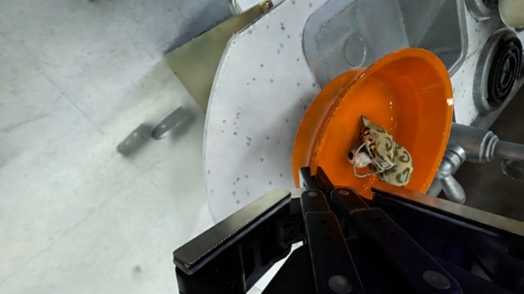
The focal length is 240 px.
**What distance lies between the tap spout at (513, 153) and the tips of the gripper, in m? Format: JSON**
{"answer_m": 0.250}

